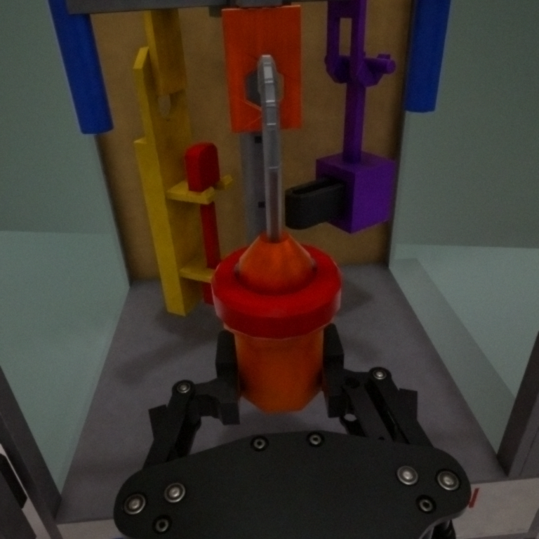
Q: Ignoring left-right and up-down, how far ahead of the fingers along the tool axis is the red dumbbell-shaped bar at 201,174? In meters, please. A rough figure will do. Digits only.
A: 0.07
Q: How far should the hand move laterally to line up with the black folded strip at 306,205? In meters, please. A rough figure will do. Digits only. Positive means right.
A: +0.02
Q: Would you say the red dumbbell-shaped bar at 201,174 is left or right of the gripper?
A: left
